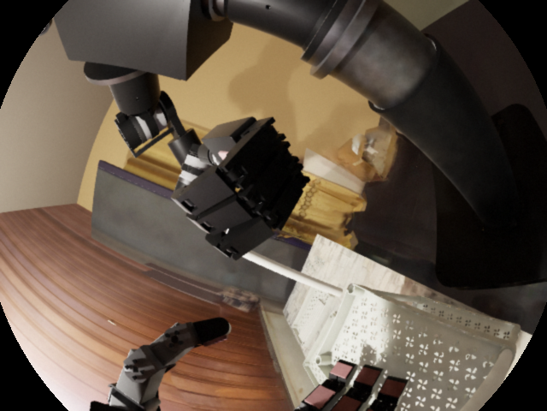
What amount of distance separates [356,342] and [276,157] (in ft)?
0.934

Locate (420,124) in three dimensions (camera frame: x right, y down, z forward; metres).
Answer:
(0.204, -0.112, 0.210)

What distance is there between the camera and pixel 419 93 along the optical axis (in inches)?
6.70

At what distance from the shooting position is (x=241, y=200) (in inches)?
7.71

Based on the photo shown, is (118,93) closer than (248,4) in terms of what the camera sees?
No

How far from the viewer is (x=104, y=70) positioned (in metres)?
0.231

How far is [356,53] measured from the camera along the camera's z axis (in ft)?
0.544

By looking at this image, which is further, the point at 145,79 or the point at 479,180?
the point at 145,79

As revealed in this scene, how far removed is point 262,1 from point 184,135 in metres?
0.512

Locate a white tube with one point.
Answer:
(327, 286)

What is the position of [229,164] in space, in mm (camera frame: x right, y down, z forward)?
(-38, -35, 167)

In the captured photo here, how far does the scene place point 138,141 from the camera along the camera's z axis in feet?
1.594

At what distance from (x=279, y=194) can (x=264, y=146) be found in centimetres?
5.4

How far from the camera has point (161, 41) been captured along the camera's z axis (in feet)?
0.594

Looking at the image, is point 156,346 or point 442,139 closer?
point 156,346

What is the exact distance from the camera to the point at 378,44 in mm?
148

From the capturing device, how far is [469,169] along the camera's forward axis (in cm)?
22.6

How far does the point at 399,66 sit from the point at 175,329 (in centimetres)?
34.0
